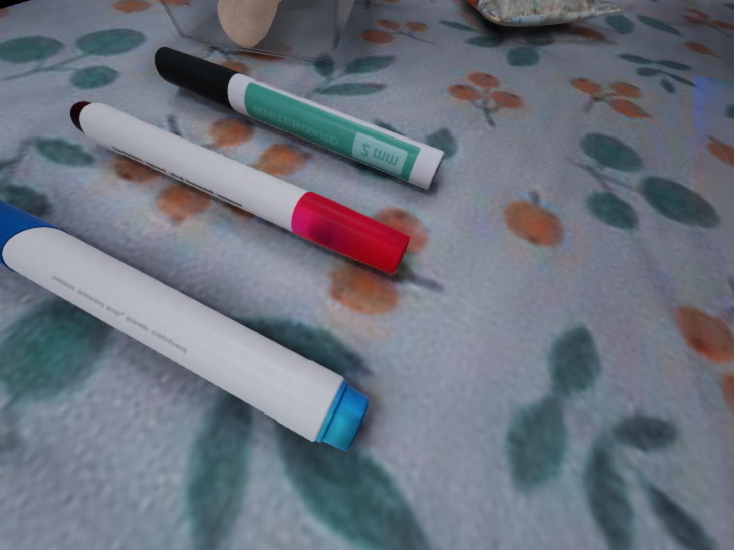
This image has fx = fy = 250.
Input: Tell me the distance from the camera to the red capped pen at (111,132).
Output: approximately 94 millimetres
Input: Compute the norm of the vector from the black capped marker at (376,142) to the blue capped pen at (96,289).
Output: approximately 103 millimetres
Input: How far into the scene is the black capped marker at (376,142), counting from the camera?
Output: approximately 105 millimetres
